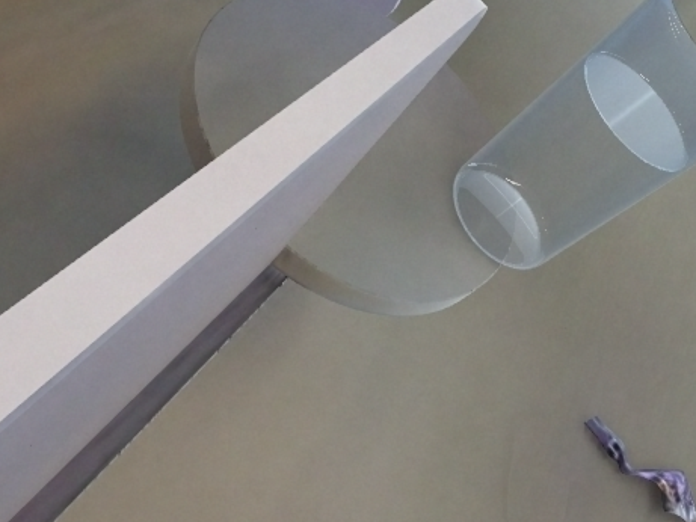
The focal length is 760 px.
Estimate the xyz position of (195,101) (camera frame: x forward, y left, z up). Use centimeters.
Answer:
(32.8, 6.3, 6.9)

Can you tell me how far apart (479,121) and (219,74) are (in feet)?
0.53

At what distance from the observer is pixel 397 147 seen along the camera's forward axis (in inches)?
15.06

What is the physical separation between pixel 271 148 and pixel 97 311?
3.6 centimetres

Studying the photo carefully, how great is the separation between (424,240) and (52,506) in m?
0.19

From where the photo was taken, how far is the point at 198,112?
32.6 cm

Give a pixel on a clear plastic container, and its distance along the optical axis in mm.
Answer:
[597,112], 305 mm

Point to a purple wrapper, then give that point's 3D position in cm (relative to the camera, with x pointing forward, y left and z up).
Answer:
[683, 501], at (59.1, -26.6, -18.7)

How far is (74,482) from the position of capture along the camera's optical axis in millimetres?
255

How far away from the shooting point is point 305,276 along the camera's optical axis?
32.7 cm

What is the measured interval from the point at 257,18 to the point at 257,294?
14.3 cm

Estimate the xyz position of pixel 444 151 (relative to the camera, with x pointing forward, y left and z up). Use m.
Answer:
(0.401, -0.053, 0.060)

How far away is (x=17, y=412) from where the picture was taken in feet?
0.26

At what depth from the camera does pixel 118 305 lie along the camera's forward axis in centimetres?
8.8

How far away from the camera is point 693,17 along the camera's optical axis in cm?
26.8

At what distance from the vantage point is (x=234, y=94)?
0.34 metres
